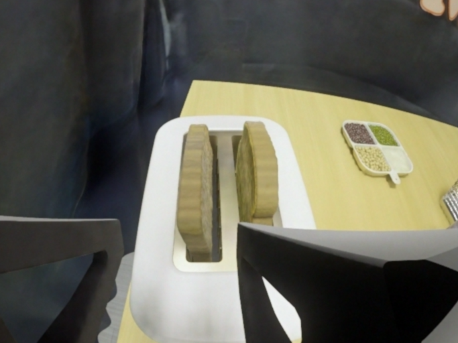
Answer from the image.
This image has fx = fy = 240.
Operator: How much should the hand move in the plane normal to the approach direction to point right at the toast slice at <199, 166>? Tell me briefly.
Robot: 0.1 in right and 0.5 in up in the gripper's frame.
Operator: What's the horizontal offset of point <276, 311> from the tool tip in this view? Tell me briefly.
Robot: Close to 2.1 in right.
Operator: quick check: point <261, 173> left or right of the tool tip
Tell me briefly.
Robot: The answer is right.
